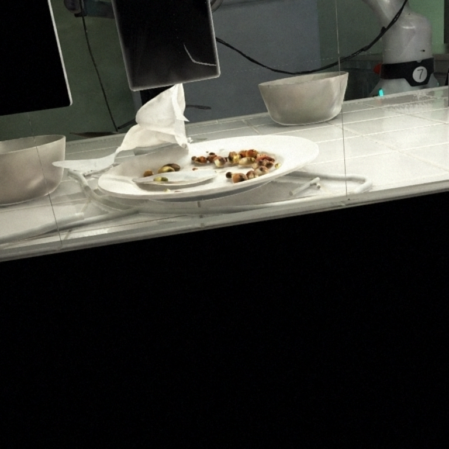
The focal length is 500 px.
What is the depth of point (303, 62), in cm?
220.7
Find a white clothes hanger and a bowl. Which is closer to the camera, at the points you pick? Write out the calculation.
White clothes hanger: pixel (51, 228), depth: about 39.4 cm
Bowl: pixel (303, 96), depth: about 75.3 cm
Comparison: 39.4 < 75.3
Answer: white clothes hanger
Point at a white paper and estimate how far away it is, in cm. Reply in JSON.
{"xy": [163, 110], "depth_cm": 47.7}
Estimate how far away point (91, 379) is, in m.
0.43
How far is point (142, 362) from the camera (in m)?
0.43
